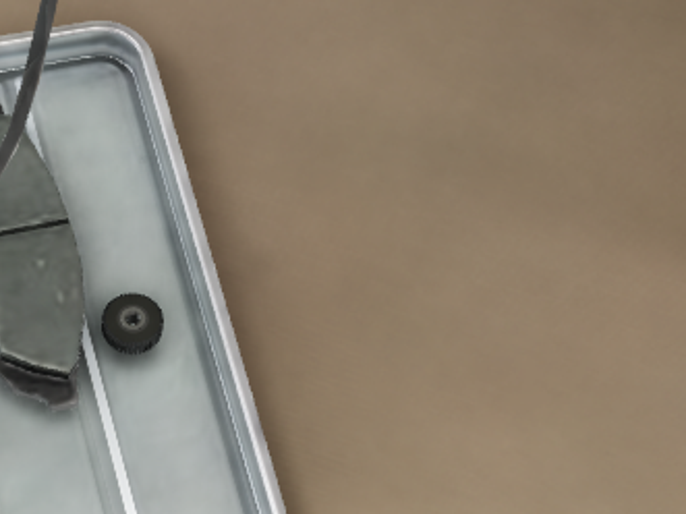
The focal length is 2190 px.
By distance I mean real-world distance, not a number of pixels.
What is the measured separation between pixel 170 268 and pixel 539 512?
0.491ft

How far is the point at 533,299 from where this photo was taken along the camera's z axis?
771 mm

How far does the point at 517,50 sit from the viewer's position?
82.2cm

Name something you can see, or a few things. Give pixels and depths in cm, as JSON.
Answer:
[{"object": "small black gear", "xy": [119, 320], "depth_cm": 72.9}]

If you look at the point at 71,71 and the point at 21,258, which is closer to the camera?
the point at 21,258

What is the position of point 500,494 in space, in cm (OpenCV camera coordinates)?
(5.3, 7.9, 73.1)

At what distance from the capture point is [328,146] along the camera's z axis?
2.589 feet

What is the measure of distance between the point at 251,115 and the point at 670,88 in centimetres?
15.9

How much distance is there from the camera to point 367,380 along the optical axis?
74.7 centimetres

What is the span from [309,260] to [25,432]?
0.394 feet

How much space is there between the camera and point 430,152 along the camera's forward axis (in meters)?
0.794

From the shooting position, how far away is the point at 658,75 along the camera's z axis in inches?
32.46

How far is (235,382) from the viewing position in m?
0.720

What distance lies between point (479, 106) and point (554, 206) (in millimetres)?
48

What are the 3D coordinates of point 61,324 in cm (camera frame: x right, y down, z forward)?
(-9.3, 2.2, 71.9)

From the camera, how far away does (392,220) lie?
778mm
